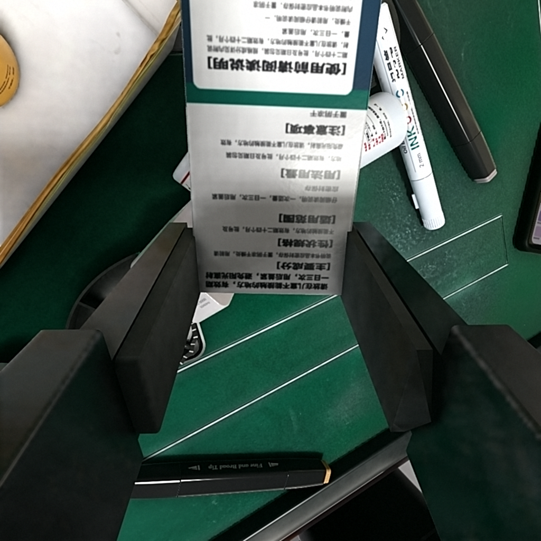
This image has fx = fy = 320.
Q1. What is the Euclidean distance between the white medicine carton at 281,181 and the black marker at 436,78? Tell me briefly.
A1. Looks like 214 millimetres.

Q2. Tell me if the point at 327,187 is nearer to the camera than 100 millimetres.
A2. Yes.

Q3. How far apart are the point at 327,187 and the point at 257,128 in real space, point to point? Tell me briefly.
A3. 18 millimetres

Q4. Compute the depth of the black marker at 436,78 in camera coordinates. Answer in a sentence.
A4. Its depth is about 214 millimetres.

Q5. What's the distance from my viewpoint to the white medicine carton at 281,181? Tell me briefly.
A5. 65 millimetres or so.

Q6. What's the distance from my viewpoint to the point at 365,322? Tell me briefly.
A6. 57 millimetres or so.

